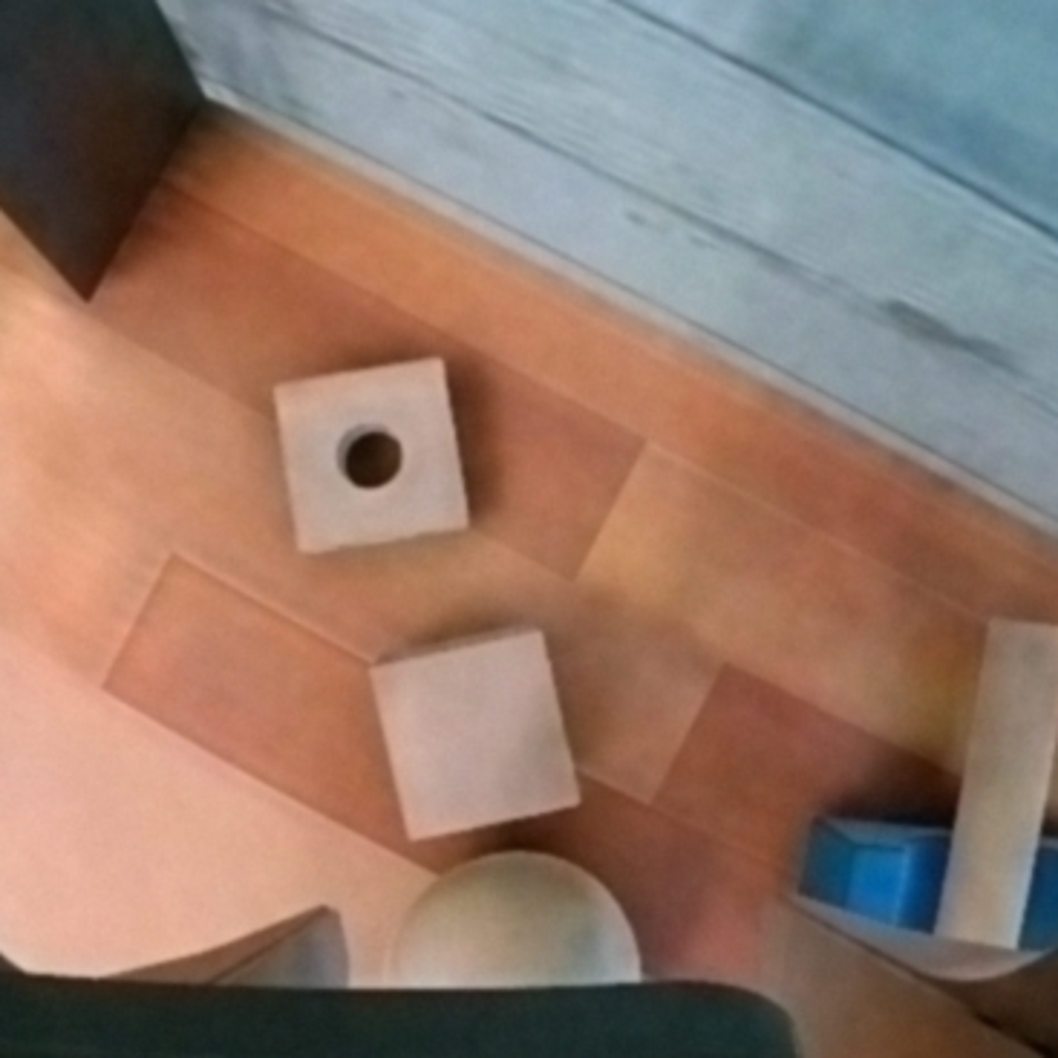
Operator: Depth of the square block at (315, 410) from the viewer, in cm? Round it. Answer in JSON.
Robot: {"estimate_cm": 22}
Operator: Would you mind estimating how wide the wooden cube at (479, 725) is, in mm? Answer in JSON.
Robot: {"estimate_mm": 28}
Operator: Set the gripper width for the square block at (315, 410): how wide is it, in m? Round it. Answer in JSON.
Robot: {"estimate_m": 0.03}
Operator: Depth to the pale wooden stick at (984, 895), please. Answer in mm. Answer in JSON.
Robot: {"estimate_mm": 208}
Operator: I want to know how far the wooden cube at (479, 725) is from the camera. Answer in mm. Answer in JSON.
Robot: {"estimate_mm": 203}
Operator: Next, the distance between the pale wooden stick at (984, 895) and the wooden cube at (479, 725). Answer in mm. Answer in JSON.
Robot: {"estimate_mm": 93}
